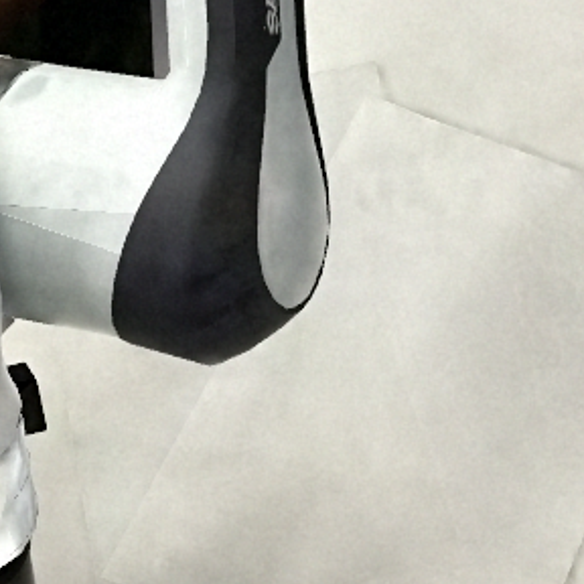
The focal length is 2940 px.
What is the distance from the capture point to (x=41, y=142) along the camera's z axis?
1052 millimetres

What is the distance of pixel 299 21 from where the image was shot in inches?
41.97

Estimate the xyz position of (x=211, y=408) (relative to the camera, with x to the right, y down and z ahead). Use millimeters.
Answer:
(-36, 52, 1311)

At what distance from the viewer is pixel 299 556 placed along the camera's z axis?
4.169 feet

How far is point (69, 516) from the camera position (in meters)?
1.28

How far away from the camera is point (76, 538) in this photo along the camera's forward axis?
127.7 centimetres

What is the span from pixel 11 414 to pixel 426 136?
395mm

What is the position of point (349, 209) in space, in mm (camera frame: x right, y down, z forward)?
(27, -38, 1374)

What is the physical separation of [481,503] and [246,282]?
0.29 m

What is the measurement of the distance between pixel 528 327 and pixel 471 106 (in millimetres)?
131

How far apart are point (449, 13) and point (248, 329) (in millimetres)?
432

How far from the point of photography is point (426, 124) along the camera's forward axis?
1402mm

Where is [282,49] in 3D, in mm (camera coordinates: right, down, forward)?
(-3, -87, 1052)

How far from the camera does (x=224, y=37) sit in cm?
102.9

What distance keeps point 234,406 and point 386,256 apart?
108 mm

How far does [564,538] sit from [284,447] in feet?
0.43

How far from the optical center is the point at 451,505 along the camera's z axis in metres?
1.29

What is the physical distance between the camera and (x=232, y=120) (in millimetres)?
1028
